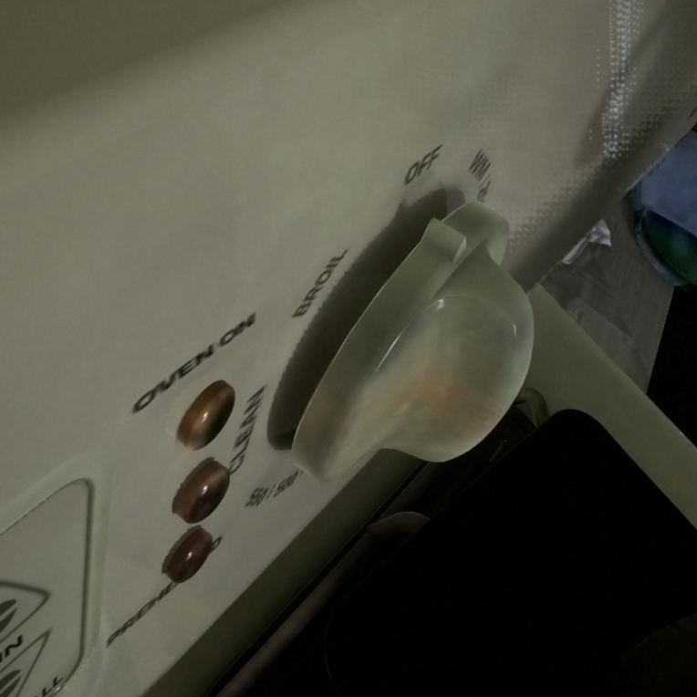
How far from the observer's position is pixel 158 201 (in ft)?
0.263

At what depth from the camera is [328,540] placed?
0.379 m

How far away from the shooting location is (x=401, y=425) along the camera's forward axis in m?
0.156

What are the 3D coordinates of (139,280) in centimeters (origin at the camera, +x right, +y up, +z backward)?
(-1.9, 0.6, -8.6)

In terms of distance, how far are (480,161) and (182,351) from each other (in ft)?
0.242

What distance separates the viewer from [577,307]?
0.766 metres

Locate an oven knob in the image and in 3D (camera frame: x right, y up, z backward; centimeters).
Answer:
[452, 335], at (1.5, 0.2, -13.5)

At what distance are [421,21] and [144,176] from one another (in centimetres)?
4.2

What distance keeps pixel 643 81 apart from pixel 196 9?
0.187 metres

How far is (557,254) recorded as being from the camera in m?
0.286

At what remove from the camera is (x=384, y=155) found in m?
0.118

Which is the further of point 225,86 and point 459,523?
point 459,523

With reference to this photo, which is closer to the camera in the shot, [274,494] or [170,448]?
[170,448]

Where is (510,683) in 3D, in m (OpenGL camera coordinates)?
(0.055, -0.114, -0.318)

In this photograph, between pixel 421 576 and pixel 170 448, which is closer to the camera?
pixel 170 448

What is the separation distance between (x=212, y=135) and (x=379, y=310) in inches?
2.08

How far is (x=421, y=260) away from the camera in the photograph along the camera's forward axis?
0.132 m

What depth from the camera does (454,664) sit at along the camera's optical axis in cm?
31.2
